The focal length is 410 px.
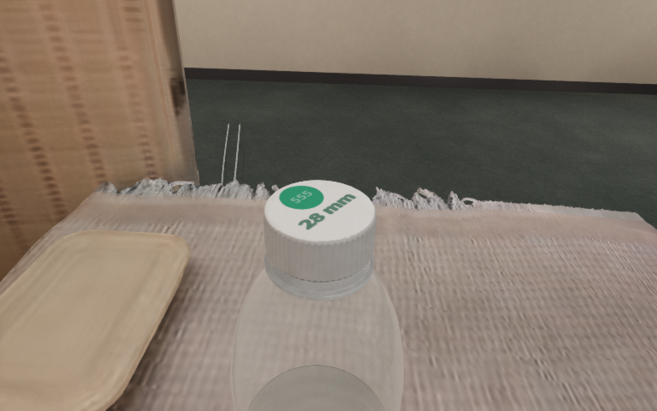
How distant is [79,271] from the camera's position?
34.9 cm

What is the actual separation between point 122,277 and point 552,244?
449 millimetres

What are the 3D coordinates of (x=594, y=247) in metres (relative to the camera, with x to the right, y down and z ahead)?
(0.304, 0.048, 0.464)

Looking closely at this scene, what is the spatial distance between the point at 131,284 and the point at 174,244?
0.172 ft

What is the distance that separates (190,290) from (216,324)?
51 millimetres

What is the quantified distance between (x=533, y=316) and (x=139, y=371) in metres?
0.340

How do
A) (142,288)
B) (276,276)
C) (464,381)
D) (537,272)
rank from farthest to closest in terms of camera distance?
(537,272) → (142,288) → (464,381) → (276,276)

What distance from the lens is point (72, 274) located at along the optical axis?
0.345 meters

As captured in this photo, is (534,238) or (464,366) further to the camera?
(534,238)

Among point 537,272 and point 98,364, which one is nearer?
point 98,364

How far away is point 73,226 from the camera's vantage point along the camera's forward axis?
1.471 ft

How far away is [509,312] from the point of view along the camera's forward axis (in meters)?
0.376

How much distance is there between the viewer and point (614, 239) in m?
0.479

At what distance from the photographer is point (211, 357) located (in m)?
0.322

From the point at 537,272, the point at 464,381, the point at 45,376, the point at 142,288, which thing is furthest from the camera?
the point at 537,272

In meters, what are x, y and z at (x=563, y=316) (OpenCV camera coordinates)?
(0.217, 0.102, 0.374)

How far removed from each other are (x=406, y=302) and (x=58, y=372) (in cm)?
27.6

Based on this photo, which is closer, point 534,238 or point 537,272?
point 537,272

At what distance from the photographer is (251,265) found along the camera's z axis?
0.414 m

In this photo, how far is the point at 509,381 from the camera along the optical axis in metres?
0.315

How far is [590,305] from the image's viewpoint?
1.271ft

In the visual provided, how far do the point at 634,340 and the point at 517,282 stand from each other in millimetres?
102

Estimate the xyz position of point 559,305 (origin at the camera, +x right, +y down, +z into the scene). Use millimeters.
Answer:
(219, 95, 386)
